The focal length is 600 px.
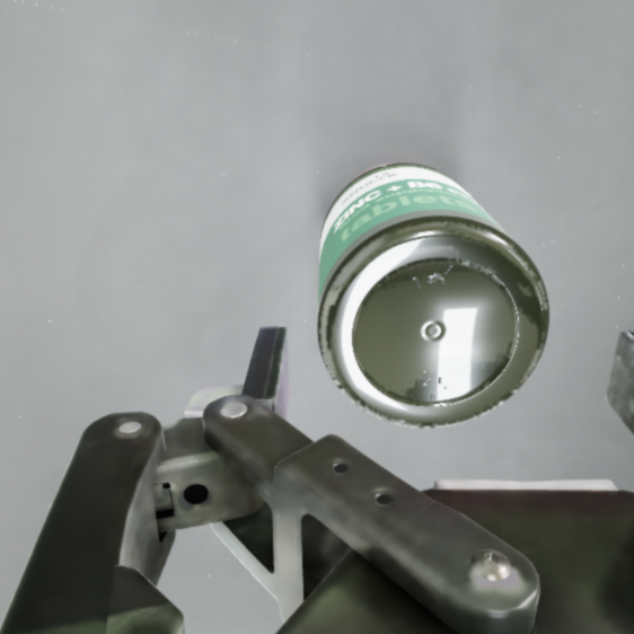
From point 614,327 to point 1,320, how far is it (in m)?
0.295

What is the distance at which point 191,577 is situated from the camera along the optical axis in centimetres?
35.7

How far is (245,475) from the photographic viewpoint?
0.104 metres

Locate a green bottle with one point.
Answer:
(410, 292)

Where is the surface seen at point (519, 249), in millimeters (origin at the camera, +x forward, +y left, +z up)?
(154, -52, 17)

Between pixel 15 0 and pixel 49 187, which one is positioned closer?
pixel 15 0

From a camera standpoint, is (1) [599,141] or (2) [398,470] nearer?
(1) [599,141]

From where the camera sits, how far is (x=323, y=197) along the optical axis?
0.264m

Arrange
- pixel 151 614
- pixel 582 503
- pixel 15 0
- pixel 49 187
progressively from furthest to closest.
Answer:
pixel 49 187
pixel 15 0
pixel 582 503
pixel 151 614

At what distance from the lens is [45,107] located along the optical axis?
25.1 centimetres

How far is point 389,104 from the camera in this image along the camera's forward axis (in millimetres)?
248

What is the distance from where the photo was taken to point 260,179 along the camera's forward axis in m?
0.262

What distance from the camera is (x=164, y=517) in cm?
11.1

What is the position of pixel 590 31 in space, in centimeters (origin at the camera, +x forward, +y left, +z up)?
(23.6, -10.8, 11.3)

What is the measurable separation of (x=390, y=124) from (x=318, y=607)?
0.213 meters

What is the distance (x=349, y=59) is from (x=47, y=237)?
155 millimetres

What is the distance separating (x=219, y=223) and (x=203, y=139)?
37mm

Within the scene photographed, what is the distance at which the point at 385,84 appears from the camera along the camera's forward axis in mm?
245
